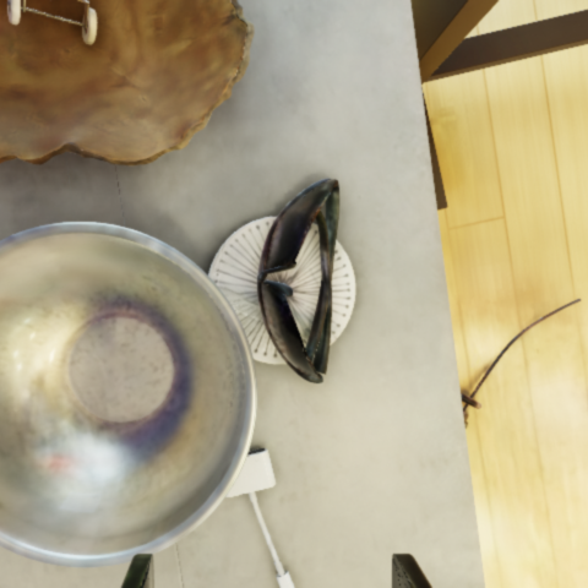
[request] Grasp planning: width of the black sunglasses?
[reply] About 5.2 centimetres.
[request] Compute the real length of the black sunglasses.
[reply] About 11.8 centimetres.
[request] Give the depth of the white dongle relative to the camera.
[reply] About 32.1 centimetres.
